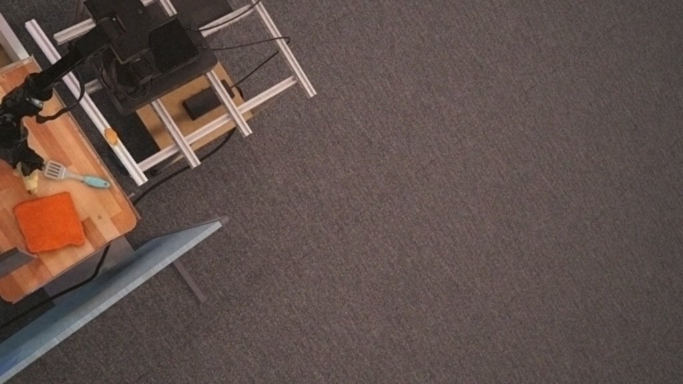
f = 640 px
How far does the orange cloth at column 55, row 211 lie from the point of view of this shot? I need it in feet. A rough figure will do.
~4 ft
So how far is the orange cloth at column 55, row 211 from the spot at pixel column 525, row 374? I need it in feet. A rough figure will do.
~6 ft
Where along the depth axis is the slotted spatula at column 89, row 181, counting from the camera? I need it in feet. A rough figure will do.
~4 ft
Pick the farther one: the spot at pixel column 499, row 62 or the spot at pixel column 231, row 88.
the spot at pixel column 499, row 62
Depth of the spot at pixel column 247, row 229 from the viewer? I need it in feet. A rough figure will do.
~6 ft
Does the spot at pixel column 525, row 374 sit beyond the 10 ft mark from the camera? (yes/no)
no
